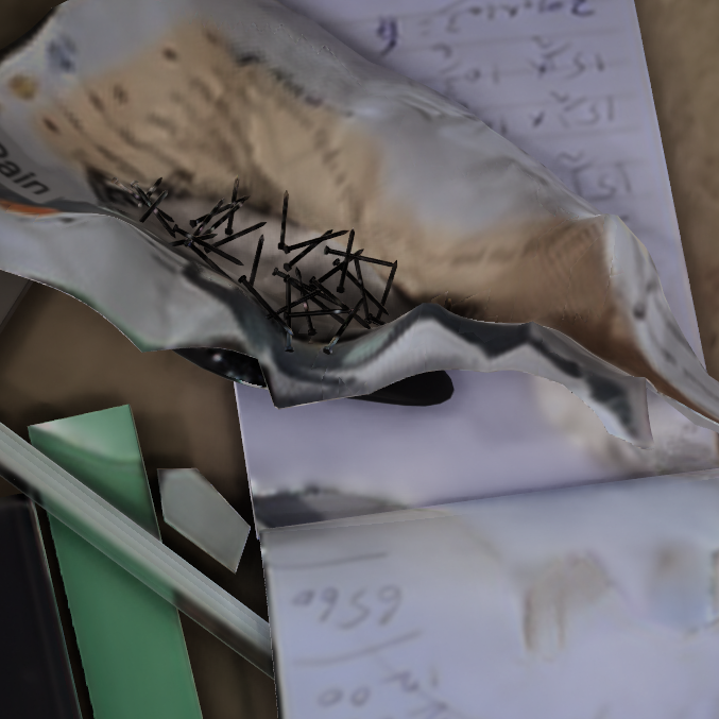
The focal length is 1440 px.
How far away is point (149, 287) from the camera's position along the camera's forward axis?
0.274 metres

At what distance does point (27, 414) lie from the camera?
0.323 metres

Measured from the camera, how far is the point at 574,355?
10.57 inches

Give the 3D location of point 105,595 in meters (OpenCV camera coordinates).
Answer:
(-0.054, 0.050, 0.307)

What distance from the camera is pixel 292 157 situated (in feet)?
1.022

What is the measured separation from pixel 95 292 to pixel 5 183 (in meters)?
0.035

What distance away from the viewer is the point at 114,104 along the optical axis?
0.311 meters

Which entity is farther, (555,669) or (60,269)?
(555,669)

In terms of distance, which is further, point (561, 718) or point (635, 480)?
point (635, 480)

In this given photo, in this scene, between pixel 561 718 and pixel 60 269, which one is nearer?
pixel 60 269

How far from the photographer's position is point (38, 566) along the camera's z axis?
30.4 centimetres

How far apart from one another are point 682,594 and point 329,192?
11.3 cm

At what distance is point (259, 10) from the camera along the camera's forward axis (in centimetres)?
32.2

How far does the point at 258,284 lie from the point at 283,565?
0.192ft

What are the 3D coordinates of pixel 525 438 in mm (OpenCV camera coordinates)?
(37, 17, 321)

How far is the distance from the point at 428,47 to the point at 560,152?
39 mm

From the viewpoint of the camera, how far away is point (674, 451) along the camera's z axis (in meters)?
0.324
